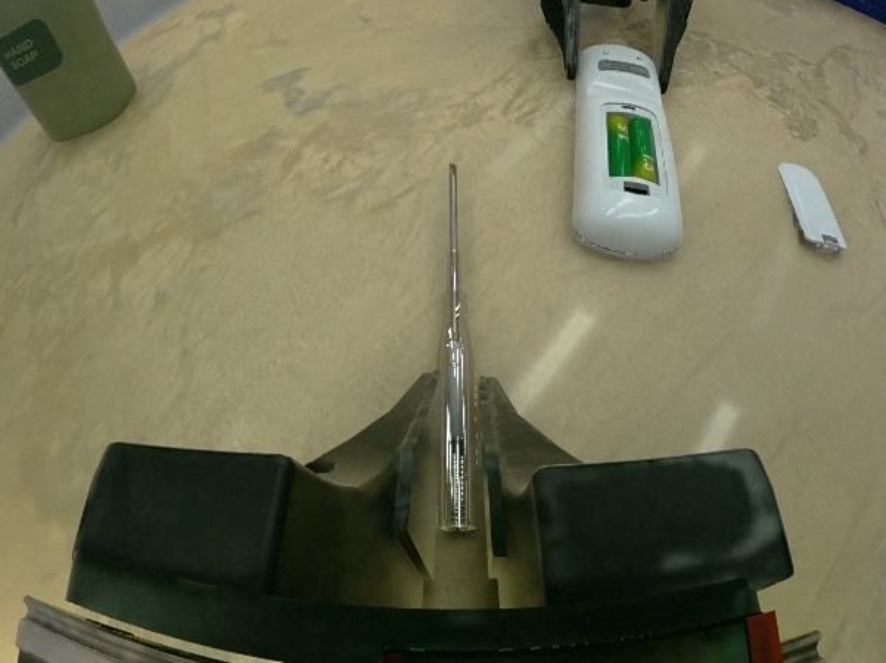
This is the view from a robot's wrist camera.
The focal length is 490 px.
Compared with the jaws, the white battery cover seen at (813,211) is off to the right.
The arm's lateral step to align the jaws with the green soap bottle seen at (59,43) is 245 millimeters left.
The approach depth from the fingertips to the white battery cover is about 79 millimeters.
